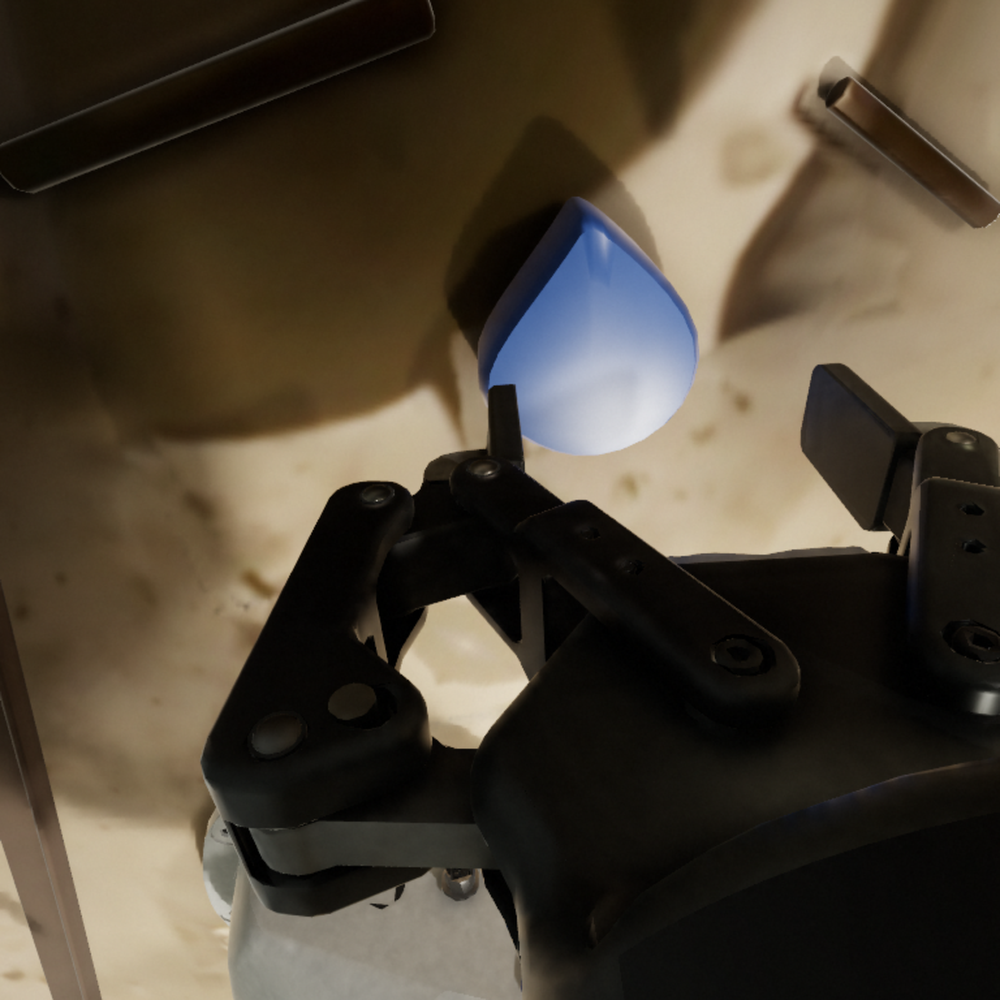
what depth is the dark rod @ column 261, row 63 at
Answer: 17.3cm
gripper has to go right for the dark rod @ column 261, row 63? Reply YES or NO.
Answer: NO
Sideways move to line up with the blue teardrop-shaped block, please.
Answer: Left by 1.5cm
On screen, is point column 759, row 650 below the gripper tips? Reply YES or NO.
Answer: YES
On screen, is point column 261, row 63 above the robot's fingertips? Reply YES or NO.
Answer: YES
